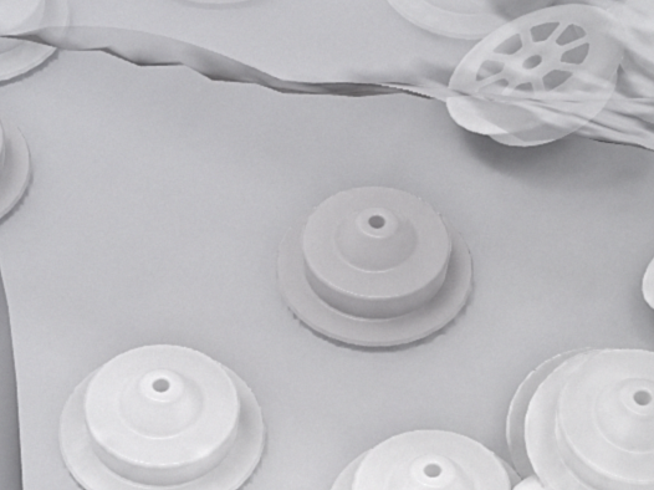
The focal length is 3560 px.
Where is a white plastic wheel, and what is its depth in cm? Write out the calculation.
Position in the image: (338, 268)
Edges: (304, 213), (443, 325)
Size in pixels = √((443 − 304)² + (325 − 213)²) = 179 px
True size ≈ 2.6 cm
Distance from the camera = focal length × true size ÷ size in pixels = 3560 × 2.6 ÷ 179 = 51.7 cm
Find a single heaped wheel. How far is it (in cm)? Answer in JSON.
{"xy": [598, 428], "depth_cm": 46.9}
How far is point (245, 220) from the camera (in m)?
0.52
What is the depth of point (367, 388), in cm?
49.8
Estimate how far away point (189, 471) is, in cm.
48.1
